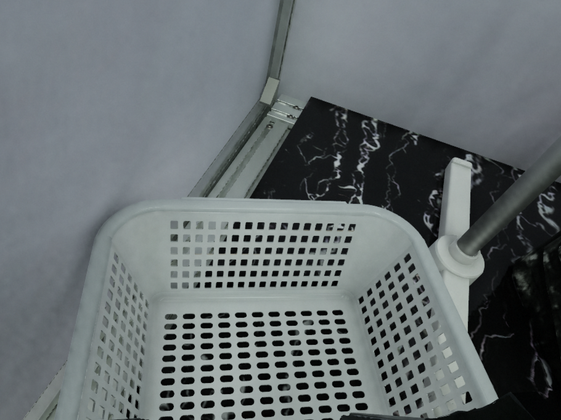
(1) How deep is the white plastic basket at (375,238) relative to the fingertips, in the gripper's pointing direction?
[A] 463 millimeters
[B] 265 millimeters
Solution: B
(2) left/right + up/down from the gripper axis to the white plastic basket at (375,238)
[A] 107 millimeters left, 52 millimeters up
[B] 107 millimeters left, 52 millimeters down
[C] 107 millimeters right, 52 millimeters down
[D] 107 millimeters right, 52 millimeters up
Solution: C
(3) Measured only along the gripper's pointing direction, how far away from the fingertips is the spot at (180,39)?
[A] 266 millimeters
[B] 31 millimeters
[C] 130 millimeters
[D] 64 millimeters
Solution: A
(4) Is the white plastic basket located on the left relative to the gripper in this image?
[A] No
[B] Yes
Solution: A
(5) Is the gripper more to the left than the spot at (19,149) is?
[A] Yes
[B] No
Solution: B
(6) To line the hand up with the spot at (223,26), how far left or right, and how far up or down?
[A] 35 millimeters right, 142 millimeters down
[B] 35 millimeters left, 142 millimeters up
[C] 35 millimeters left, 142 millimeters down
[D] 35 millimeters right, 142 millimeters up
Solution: B
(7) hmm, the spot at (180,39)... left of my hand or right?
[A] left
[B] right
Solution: A
